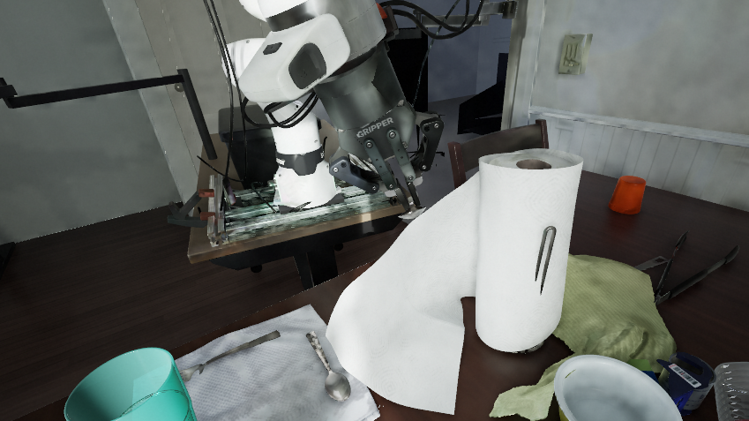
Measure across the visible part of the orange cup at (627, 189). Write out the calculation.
Actual size: about 10.3 cm
Opposite edges: (623, 213), (631, 175)
Apparent size = sqrt((631 - 623)^2 + (213 - 175)^2) = 39 px
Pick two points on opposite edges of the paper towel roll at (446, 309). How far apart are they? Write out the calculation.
Actual size: about 37.6 cm
Opposite edges: (366, 385), (578, 186)
Apparent size = sqrt((578 - 366)^2 + (385 - 186)^2) = 291 px
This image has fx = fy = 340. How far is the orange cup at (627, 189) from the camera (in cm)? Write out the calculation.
Depth = focal length * actual size / apparent size = 340 * 10.3 / 39 = 89.8 cm
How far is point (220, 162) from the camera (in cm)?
135.4
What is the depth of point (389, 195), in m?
0.398
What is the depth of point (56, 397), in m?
1.372
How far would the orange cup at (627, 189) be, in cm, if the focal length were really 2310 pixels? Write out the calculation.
Depth = focal length * actual size / apparent size = 2310 * 10.3 / 39 = 610.1 cm
